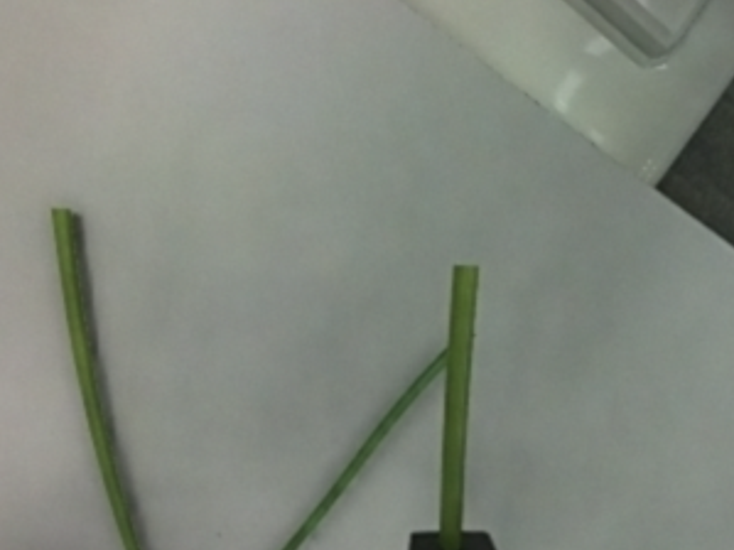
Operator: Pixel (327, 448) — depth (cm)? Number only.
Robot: 19.1
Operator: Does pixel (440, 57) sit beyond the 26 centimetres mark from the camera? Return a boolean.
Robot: false
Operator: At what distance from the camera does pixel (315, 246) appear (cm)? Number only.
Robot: 18.2
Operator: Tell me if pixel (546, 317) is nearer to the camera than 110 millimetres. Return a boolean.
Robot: false
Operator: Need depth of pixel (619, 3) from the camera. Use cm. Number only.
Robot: 54.0
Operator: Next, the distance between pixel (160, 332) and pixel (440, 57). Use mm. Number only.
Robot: 139
